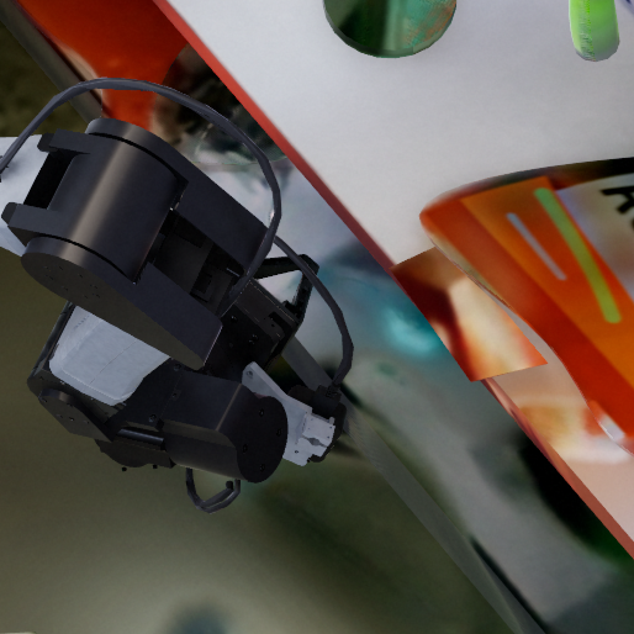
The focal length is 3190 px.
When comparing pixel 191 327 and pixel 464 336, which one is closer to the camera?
pixel 191 327

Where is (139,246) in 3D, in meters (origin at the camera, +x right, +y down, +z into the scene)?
(-0.099, -0.040, 1.783)

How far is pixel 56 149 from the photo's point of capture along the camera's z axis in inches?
71.00

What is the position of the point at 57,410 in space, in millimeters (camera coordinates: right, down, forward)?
(-165, 59, 2032)

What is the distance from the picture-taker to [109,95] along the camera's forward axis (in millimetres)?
2443

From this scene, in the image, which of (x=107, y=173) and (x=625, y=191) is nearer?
(x=107, y=173)

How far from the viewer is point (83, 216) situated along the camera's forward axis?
1.769 m

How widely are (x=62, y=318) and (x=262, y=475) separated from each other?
0.534 feet

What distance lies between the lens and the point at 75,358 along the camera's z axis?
77.23 inches

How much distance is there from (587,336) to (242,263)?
0.949 feet

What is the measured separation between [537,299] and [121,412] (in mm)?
276

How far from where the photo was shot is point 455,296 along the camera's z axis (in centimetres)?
201.8

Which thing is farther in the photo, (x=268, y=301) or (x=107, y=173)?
(x=268, y=301)

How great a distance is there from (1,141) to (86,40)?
64.1cm

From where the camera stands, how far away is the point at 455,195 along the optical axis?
6.748ft

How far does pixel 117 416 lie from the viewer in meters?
2.045

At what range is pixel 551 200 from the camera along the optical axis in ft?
6.704
